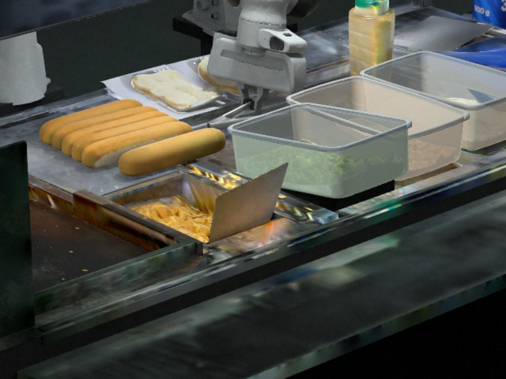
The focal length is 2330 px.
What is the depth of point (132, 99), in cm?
431.5
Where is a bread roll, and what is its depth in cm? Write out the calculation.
Location: (137, 162)
Opposite edges: (167, 138), (175, 165)
Size in pixels = √((175 − 167)² + (165 − 138)²) = 28 px
Actual size ≈ 5.0 cm
Depth = focal length × actual size ÷ size in pixels = 2330 × 5.0 ÷ 28 = 416.1 cm
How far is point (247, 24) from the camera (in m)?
4.297
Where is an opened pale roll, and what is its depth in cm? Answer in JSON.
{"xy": [162, 83], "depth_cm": 446.0}
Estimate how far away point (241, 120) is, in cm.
426.4
